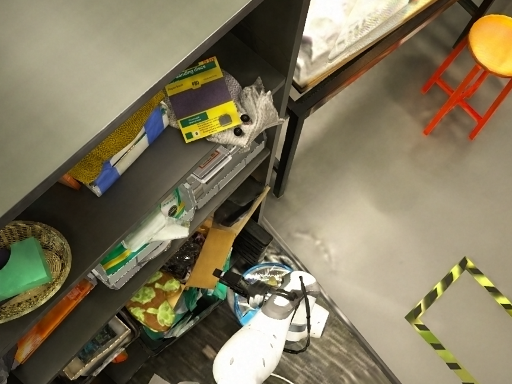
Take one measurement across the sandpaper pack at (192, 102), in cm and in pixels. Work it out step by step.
Actual size ≈ 11.8 cm
Endpoints: (173, 110), (228, 89)
Size in pixels = √((228 - 173)² + (110 - 89)²) = 59 px
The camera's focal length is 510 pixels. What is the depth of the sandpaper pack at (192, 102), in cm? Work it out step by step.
Distance from the camera = focal length · actual size / size in pixels = 510 · 11.8 / 59 = 102.0 cm
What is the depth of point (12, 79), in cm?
62.8
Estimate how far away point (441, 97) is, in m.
2.908
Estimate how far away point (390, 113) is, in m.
2.831
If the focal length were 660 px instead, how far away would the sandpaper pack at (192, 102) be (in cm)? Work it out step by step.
Distance from the camera = focal length · actual size / size in pixels = 660 · 11.8 / 59 = 132.0 cm
